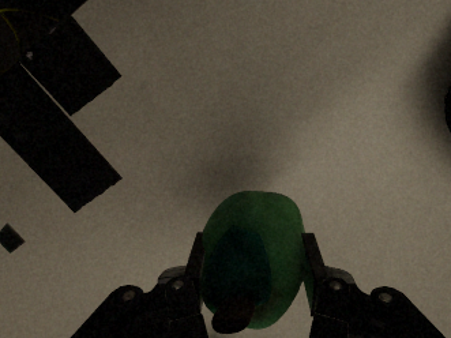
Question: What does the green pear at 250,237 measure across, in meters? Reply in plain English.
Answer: In reality, the green pear at 250,237 is 0.049 m wide.

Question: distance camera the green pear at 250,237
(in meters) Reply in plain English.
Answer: Looking through the camera, the green pear at 250,237 is about 0.140 m away.

